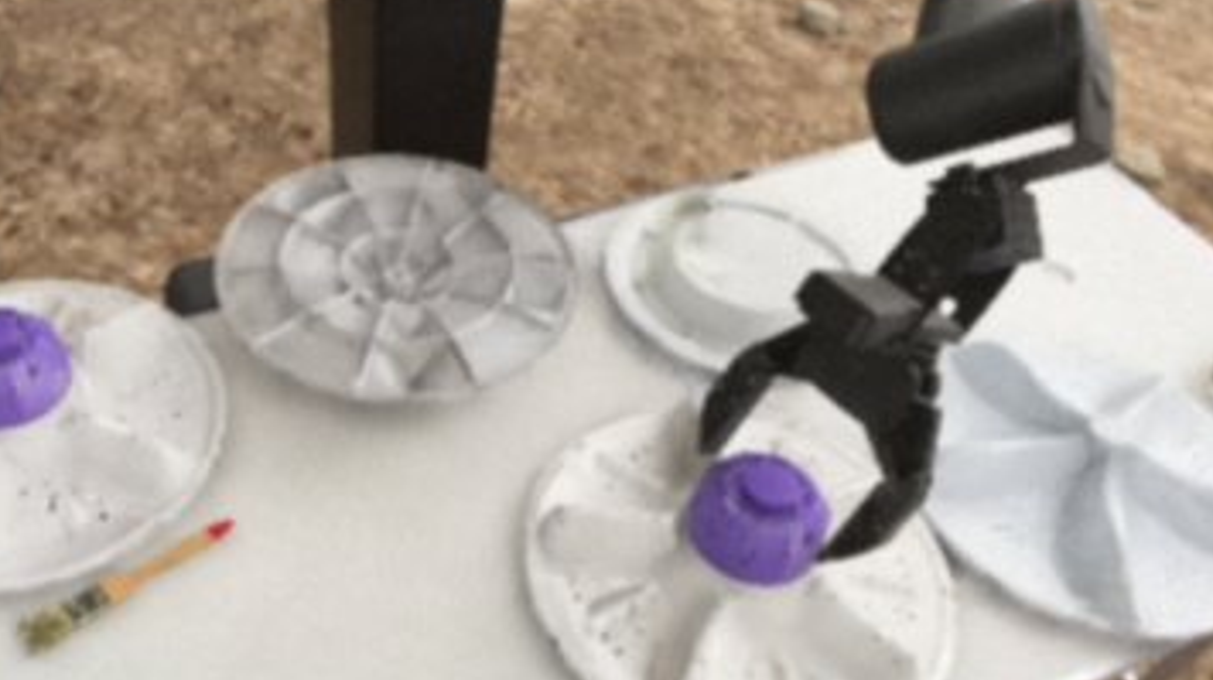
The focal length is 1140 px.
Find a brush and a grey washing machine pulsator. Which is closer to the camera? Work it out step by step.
Brush: at (80, 606), depth ≈ 78.6 cm
Grey washing machine pulsator: at (380, 278), depth ≈ 101.2 cm
Comparison: 78.6 < 101.2
Closer: brush
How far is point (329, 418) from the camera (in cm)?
92.5
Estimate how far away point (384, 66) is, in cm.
119.6
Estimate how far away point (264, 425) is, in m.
0.916
